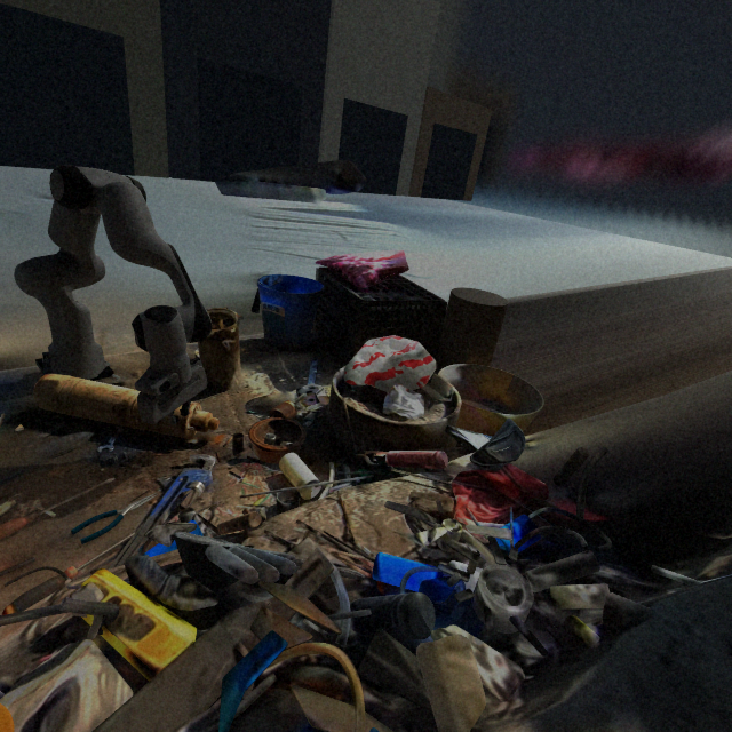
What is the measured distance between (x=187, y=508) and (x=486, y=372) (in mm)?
1167

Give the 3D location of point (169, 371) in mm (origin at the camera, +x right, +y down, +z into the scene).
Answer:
(-458, 12, 1015)

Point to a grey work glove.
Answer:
[232,559]

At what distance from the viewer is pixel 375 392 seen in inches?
55.22

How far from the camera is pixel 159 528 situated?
2.167 ft

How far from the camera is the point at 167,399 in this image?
1.05 metres

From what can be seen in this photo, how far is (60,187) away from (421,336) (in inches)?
49.46

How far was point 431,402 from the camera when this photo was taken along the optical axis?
1.36m

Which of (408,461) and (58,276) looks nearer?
(408,461)

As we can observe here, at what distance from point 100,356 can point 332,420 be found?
0.82 meters

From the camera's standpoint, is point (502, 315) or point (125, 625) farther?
point (502, 315)

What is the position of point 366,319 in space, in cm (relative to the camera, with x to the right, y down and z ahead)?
(0.2, -17.5, 164.0)

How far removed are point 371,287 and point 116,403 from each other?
41.09 inches

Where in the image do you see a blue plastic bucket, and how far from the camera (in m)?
(293,320), 1.813 m

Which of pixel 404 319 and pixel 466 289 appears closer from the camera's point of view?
pixel 404 319

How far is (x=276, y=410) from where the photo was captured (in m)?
1.33

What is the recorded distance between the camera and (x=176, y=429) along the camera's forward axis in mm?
1178

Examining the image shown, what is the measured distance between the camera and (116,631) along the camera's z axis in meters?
0.53

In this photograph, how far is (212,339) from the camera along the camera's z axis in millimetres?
1358
